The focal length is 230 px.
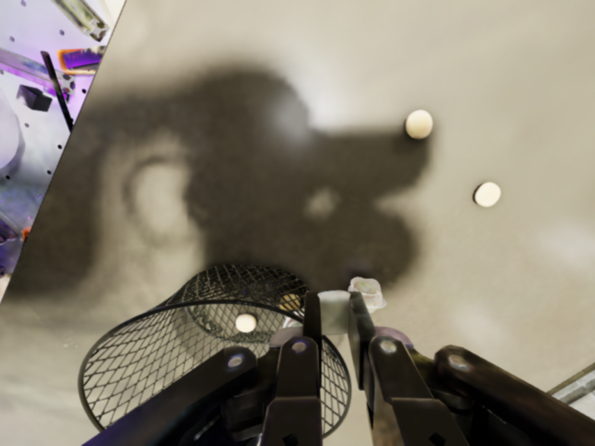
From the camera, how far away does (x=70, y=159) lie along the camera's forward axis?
232 mm

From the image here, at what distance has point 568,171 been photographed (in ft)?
0.647

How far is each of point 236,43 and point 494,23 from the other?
0.674 ft

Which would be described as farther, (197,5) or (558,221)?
(558,221)

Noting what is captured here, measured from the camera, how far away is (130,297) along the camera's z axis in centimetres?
28.2

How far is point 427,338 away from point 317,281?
164 mm

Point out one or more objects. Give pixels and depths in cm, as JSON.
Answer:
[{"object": "black wire mesh bowl", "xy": [204, 301], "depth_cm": 14.7}, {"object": "candy", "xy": [417, 120], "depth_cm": 18.7}]

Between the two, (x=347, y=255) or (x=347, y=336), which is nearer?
(x=347, y=255)

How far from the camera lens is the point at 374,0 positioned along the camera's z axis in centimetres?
17.0

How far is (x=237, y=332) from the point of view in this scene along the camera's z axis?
0.289 metres

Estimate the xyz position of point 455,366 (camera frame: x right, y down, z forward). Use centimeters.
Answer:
(4.5, 4.1, 6.1)

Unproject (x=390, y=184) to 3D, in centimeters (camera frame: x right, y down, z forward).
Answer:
(9.2, -3.7, 21.5)

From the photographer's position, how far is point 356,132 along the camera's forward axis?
202 millimetres

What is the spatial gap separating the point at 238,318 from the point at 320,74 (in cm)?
26.2

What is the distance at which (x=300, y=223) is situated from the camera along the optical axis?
235 mm

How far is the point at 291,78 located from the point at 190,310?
271 millimetres

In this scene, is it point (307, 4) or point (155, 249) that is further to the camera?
point (155, 249)

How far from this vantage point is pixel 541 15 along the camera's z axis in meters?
0.163
